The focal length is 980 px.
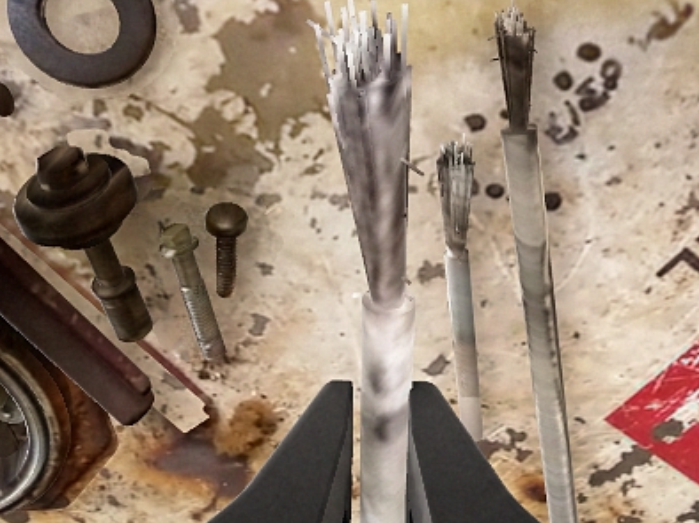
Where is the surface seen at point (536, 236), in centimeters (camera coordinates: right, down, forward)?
(4.1, -0.5, 21.2)

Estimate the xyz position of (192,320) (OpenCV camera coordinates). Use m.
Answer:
(-0.037, 0.014, 0.230)

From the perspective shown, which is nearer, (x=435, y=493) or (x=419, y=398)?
(x=435, y=493)

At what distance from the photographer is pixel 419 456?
93 mm

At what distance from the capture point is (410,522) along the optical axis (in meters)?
0.109

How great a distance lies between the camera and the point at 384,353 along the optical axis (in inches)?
4.24

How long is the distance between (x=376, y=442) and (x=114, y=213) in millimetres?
103

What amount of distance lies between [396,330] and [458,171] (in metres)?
0.104

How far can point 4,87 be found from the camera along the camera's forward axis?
20.5 cm

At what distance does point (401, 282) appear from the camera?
10.5cm

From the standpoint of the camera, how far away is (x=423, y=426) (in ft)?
0.329

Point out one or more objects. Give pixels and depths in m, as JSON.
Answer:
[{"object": "long thin brush", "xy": [518, 91], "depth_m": 0.195}, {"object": "dark reddish-brown bar", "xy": [91, 366], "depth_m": 0.233}]

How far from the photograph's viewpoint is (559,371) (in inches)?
9.18

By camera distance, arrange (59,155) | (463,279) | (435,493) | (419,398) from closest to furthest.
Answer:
(435,493) → (419,398) → (59,155) → (463,279)

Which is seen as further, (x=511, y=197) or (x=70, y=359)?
(x=70, y=359)

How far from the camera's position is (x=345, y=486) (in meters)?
0.101

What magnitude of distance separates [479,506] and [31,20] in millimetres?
152
